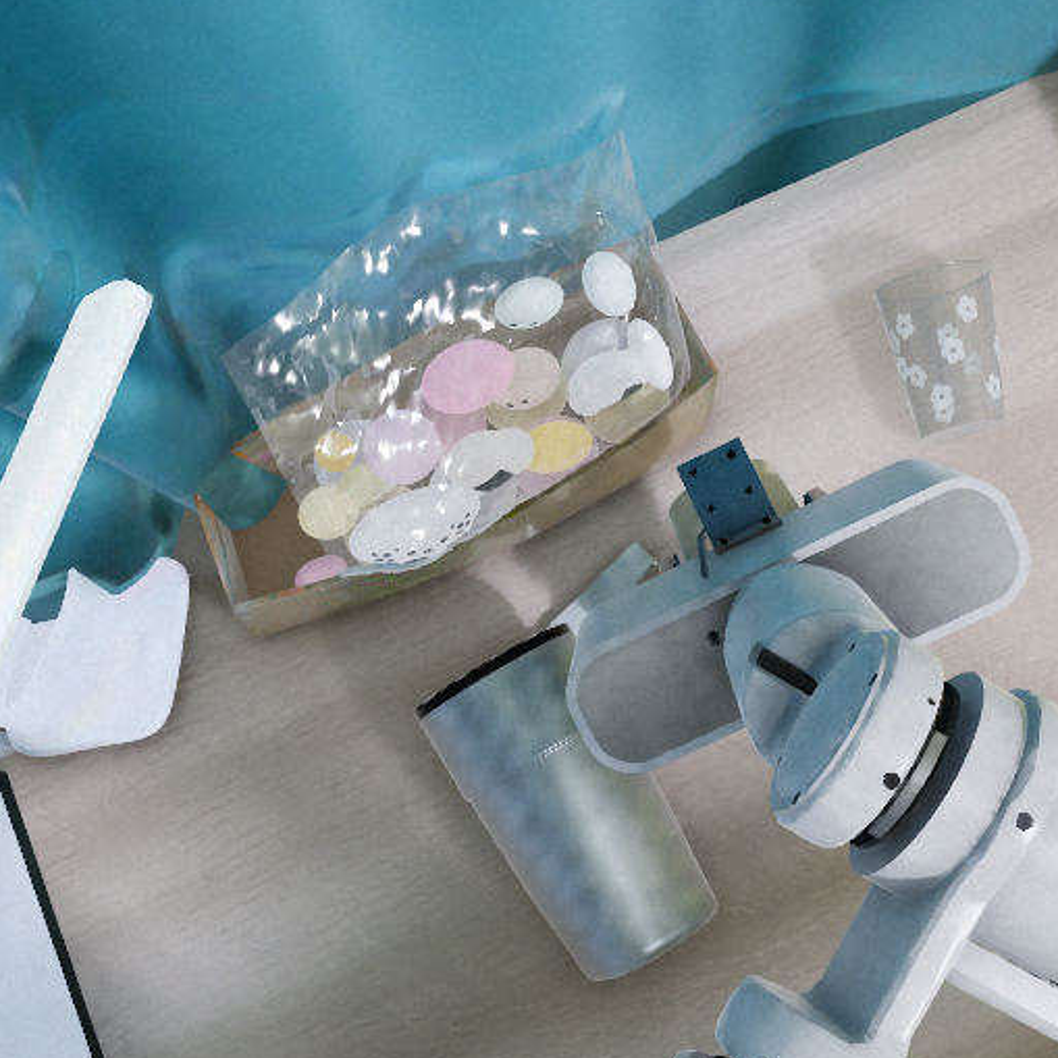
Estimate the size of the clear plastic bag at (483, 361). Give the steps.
Actual size ≈ 20.8 cm
Edges: (265, 440), (673, 294)
Apparent size = √((673 − 265)² + (440 − 294)²) = 433 px
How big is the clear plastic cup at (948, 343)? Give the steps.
Actual size ≈ 8.9 cm
Edges: (929, 266), (971, 434)
Apparent size = √((971 − 929)² + (434 − 266)²) = 173 px
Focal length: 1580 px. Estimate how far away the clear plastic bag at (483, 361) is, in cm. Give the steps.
Distance from the camera = focal length × actual size / apparent size = 1580 × 20.8 / 433 = 75.9 cm
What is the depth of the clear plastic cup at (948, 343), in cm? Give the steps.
Distance from the camera = focal length × actual size / apparent size = 1580 × 8.9 / 173 = 81.3 cm
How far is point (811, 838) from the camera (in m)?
0.40
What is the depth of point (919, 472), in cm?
56.0
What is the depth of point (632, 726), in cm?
54.7
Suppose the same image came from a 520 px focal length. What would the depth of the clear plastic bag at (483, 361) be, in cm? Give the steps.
Distance from the camera = focal length × actual size / apparent size = 520 × 20.8 / 433 = 25.0 cm
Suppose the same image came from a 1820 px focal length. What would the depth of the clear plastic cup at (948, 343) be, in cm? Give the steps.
Distance from the camera = focal length × actual size / apparent size = 1820 × 8.9 / 173 = 93.6 cm
